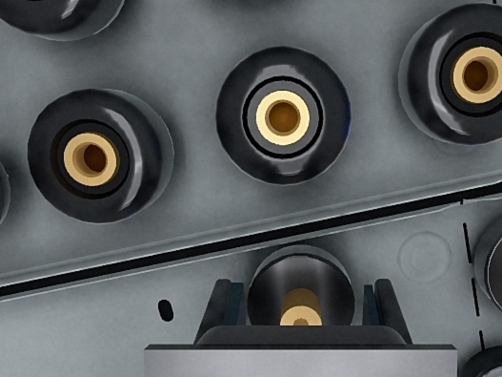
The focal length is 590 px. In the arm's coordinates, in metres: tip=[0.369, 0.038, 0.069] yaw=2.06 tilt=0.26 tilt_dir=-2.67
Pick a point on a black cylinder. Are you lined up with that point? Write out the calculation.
Black cylinder: at (473, 51)
Where the gripper would land: (303, 310)
Offset right in the image ≈ 0.038 m
Offset up in the image ≈ 0.065 m
Image right, in the arm's axes = (cos(yaw), sin(yaw)) = (cos(2.06), sin(2.06)) = (-0.470, 0.883)
Image up, in the arm's axes = (-sin(yaw), cos(yaw)) = (-0.883, -0.470)
Move = offset right · image right + offset up · image up = 0.038 · (-0.470, 0.883) + 0.065 · (-0.883, -0.470) = (-0.075, 0.003) m
Target = tip + move = (0.369, 0.038) + (-0.075, 0.003) = (0.294, 0.041) m
Length of the move = √((-0.075)² + 0.003²) = 0.075 m
Lined up (within 0.02 m)? 0.075 ≥ 0.02, so no
